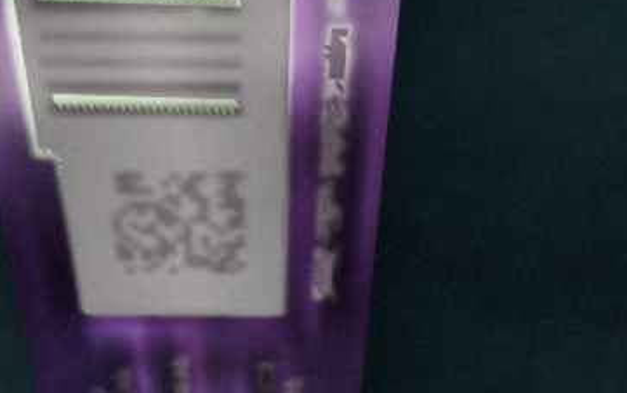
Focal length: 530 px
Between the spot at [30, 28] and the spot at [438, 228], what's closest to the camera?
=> spot at [30, 28]
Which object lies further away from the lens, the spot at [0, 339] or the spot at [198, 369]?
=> spot at [0, 339]
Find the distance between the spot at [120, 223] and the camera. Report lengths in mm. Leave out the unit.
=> 51
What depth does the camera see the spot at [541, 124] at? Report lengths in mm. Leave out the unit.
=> 106
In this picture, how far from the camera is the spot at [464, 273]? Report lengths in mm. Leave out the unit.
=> 118
